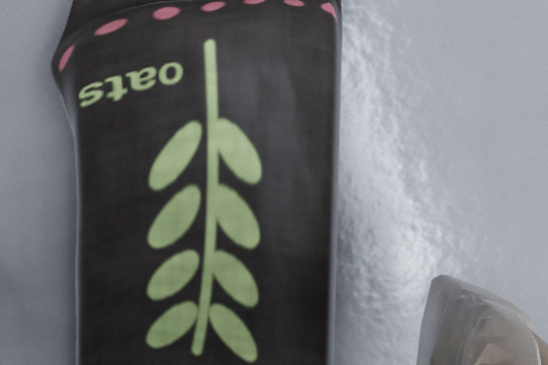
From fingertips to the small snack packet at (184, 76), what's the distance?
4.6 centimetres

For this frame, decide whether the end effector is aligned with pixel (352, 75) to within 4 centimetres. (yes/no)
no

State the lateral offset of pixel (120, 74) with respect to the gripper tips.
1.4 centimetres to the left

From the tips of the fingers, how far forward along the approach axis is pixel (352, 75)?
2.7 centimetres

